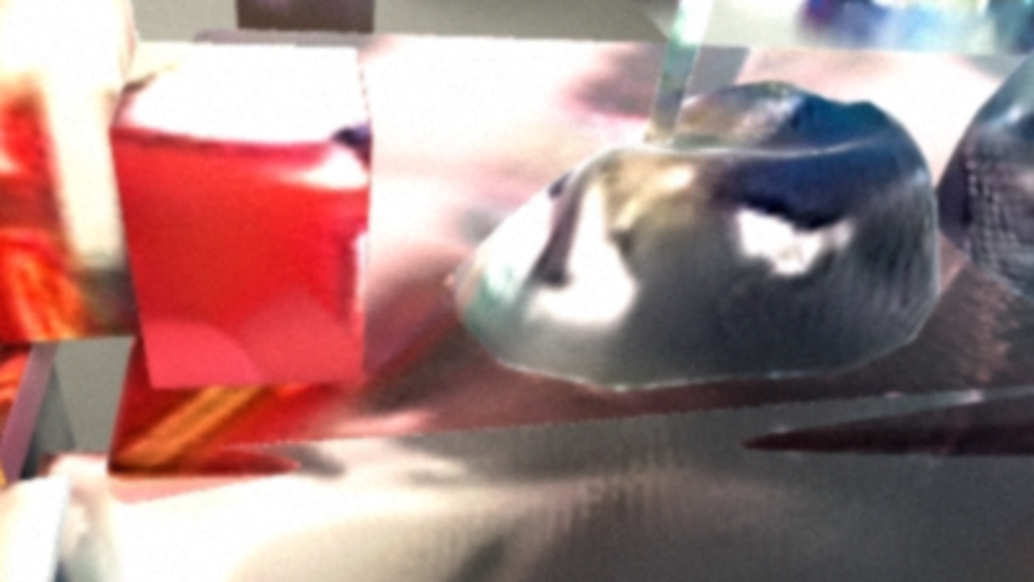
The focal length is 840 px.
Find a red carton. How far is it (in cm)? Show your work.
Location: (231, 285)
Edge pixels: (240, 45), (240, 385)
Size in pixels = 385 - 45 = 340 px
Actual size: about 16.0 cm
Distance from the camera = focal length * actual size / size in pixels = 840 * 16.0 / 340 = 39.5 cm
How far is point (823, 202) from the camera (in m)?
0.415
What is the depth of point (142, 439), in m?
0.384
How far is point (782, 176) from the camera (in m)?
0.414
